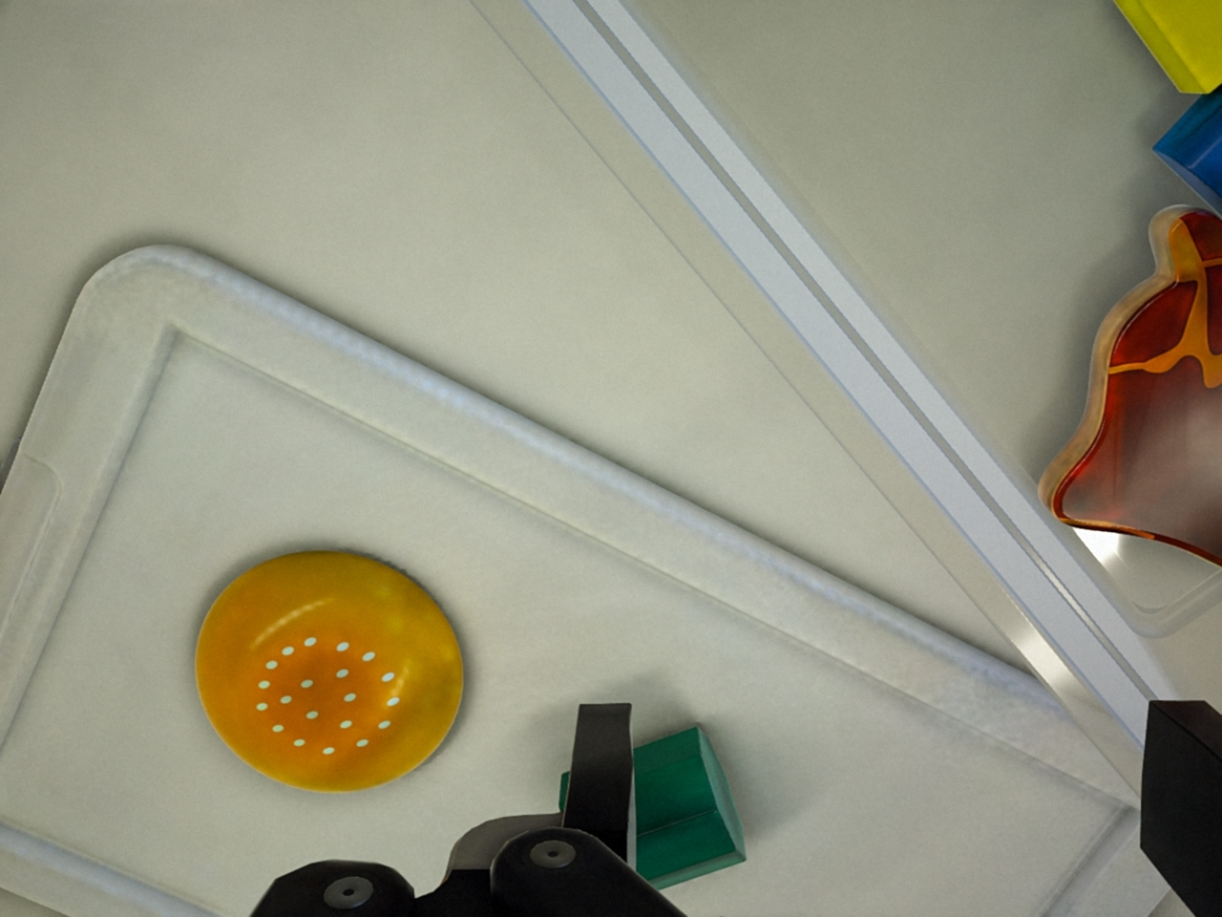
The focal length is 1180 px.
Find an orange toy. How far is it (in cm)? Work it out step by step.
Pixel: (370, 662)
Edge pixels: (194, 671), (463, 671)
Size in the image = 463 − 194 = 269 px
True size ≈ 7.0 cm
Depth = focal length × true size ÷ size in the image = 1180 × 7.0 ÷ 269 = 30.7 cm
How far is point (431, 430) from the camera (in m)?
0.295
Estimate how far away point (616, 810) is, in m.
0.125
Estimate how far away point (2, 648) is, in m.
0.315
